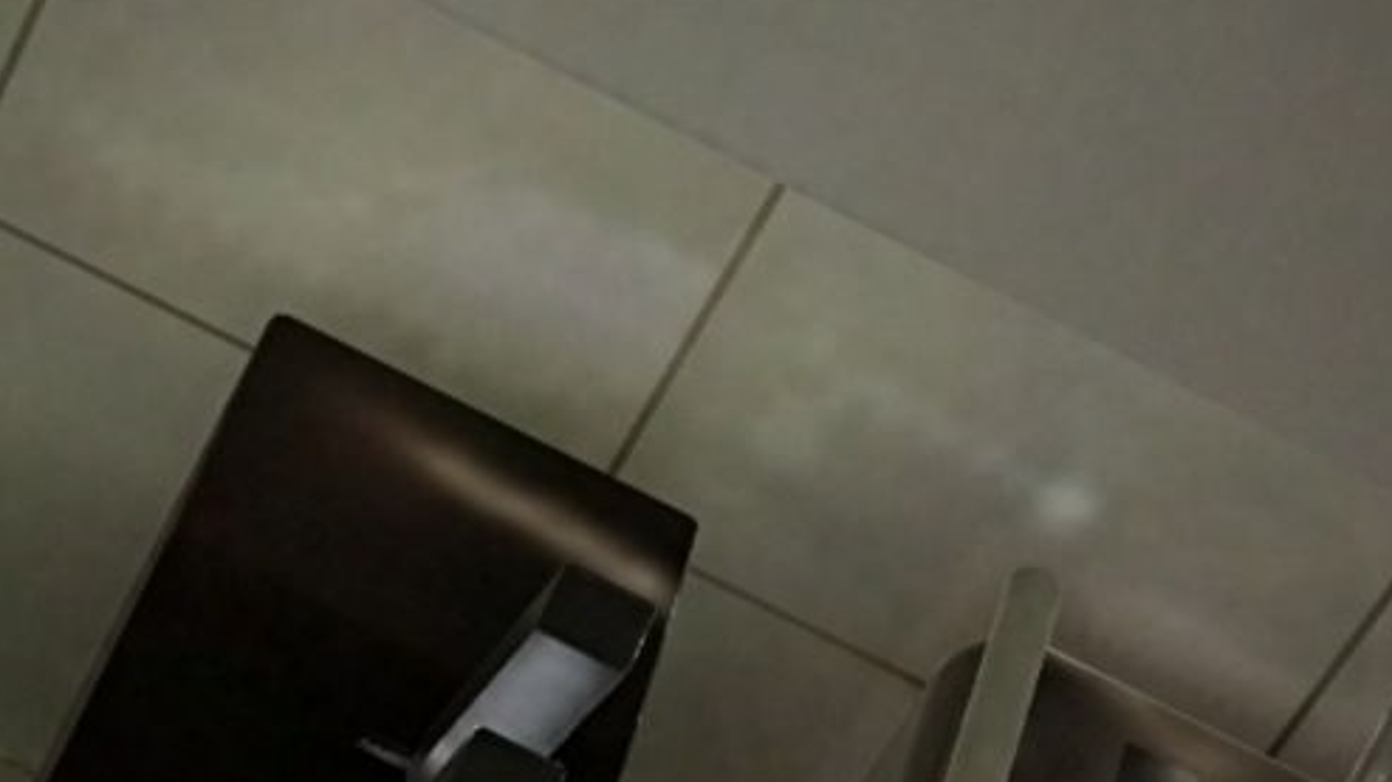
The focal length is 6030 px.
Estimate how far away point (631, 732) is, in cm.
118.5
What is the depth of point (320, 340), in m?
1.251
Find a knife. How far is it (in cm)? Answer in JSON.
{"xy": [591, 656], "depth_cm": 103.4}
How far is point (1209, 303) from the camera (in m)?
0.817
